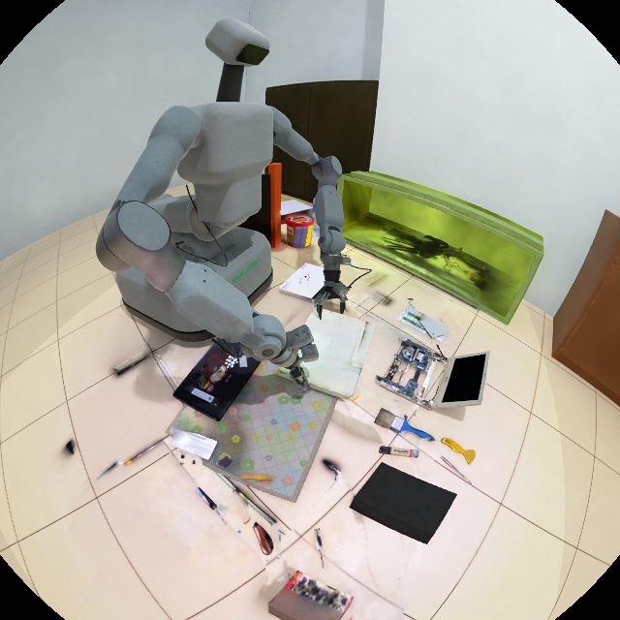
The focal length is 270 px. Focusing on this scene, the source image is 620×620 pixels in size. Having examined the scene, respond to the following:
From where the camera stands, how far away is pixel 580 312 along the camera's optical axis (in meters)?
0.791

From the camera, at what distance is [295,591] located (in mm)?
357

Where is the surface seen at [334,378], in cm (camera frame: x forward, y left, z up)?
(82.6, -7.7, -21.2)

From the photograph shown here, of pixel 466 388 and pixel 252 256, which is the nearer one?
pixel 466 388

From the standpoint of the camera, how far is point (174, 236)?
0.918 meters

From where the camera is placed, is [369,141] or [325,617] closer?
[325,617]

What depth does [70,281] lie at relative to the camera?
1.250 metres

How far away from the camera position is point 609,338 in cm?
67.3

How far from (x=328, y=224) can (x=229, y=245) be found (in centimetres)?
39.4

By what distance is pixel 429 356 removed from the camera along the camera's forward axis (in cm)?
95.4

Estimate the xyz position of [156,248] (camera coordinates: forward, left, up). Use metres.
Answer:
(0.356, 0.230, 0.092)

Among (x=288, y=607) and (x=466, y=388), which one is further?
(x=466, y=388)

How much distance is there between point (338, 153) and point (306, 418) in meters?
1.881

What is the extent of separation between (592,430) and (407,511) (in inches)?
38.14

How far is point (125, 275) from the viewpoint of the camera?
2.881 feet

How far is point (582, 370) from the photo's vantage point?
0.831 m

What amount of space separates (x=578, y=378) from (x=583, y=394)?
0.351 feet
